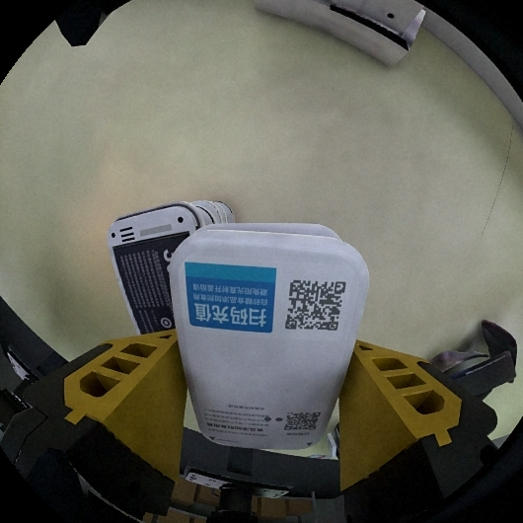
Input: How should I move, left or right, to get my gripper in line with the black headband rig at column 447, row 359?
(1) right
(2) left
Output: 1
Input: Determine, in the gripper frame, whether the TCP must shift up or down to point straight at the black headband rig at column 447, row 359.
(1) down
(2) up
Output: 1
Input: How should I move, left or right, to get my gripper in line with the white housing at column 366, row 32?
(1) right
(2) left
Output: 1
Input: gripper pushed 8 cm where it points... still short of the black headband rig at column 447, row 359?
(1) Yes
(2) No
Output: 2
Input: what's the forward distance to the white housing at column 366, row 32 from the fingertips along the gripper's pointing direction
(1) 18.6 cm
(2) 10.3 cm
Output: 2
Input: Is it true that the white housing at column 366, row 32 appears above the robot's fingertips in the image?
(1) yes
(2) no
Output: 1
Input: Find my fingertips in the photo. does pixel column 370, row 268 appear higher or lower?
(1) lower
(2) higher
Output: 2
